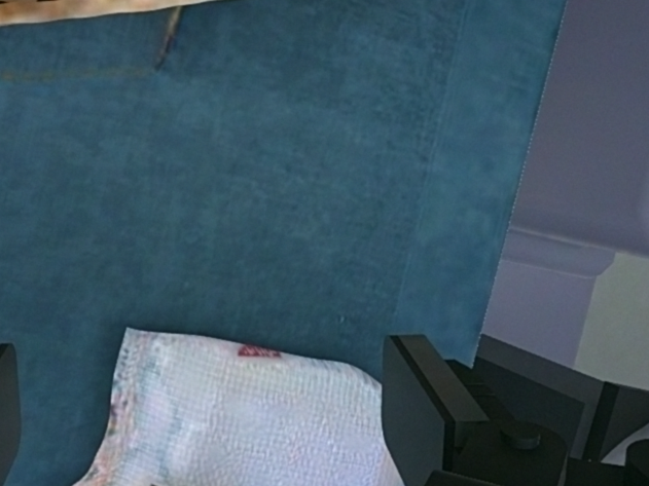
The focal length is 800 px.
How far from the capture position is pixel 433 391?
0.423ft

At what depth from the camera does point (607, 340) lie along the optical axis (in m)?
1.628

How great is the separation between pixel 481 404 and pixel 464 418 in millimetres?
15

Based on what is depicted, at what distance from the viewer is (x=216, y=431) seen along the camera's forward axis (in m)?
0.328

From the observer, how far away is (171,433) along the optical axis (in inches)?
12.66

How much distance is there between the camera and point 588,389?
1.849 feet

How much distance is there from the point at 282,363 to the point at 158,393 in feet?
0.187

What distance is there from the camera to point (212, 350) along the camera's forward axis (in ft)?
1.096

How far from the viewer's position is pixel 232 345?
343 mm

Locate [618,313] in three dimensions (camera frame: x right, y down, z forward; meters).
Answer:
(0.552, 0.133, 1.631)

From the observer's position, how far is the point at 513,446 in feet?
0.365

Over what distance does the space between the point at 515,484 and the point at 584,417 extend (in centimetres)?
41.5

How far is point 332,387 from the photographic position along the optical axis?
0.364 meters

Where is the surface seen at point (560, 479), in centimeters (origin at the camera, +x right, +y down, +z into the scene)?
(2.8, 2.9, 10.5)

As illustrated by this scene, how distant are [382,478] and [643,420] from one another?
7.77 inches

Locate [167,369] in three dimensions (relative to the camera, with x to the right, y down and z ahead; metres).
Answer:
(-0.065, 0.052, 0.326)
